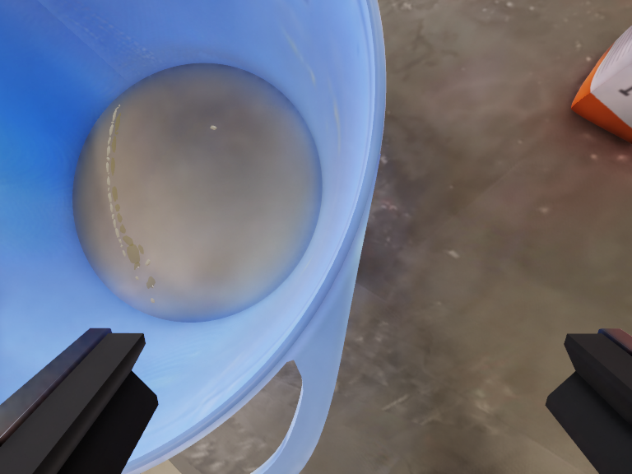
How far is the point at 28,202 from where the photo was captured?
27.3 centimetres

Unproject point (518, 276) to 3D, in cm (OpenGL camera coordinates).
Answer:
(16.9, -3.3, -27.9)

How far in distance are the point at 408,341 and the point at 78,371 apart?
26.4 cm

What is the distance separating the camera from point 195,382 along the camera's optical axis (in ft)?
0.557

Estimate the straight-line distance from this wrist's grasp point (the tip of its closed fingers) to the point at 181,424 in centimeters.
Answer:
8.6

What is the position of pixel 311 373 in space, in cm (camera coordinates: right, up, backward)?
(-0.2, -4.9, -12.1)

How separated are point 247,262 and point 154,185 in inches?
4.37

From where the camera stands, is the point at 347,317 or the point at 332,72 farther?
the point at 332,72

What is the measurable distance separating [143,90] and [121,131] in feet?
0.141

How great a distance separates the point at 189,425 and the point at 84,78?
296 mm

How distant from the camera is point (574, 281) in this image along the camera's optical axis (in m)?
0.273

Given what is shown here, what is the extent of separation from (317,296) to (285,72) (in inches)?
8.15

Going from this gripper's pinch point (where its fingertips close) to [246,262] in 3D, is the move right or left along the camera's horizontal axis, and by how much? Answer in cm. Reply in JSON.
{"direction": "left", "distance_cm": 6.8}

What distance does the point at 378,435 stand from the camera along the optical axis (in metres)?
0.283

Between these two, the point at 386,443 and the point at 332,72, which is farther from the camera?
the point at 386,443

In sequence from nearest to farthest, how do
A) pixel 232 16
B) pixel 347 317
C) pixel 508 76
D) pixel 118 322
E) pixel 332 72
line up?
1. pixel 347 317
2. pixel 332 72
3. pixel 232 16
4. pixel 118 322
5. pixel 508 76

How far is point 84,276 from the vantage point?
0.290m

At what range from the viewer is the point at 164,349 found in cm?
24.0

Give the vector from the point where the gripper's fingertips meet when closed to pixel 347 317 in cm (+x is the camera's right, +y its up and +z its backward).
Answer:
(0.3, -0.5, -2.8)

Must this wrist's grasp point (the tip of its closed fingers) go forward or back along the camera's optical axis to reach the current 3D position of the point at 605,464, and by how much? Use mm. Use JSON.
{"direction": "back", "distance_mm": 30}

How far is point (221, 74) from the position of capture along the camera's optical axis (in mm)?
299

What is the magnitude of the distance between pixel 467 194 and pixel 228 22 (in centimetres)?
23.6

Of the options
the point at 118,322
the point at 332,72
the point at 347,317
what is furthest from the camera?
the point at 118,322

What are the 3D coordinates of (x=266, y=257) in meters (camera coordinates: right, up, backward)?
(-0.042, -0.018, -0.284)

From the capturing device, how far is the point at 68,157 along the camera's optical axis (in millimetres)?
302

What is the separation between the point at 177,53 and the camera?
291mm

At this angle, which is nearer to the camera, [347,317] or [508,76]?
[347,317]
